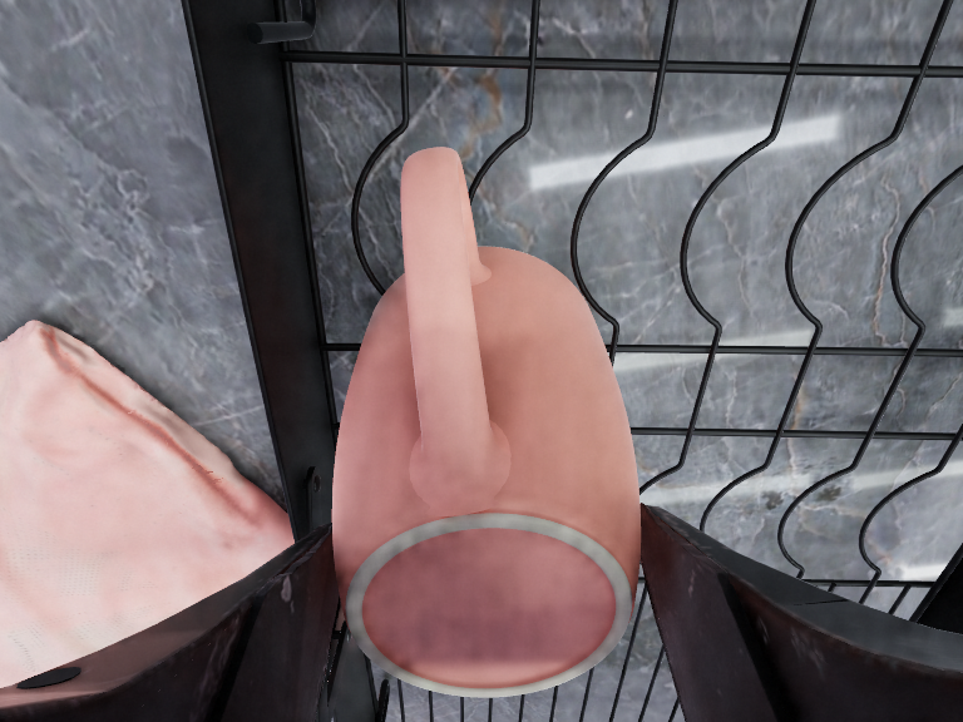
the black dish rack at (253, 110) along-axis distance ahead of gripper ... 67 millimeters
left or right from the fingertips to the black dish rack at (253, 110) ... Left
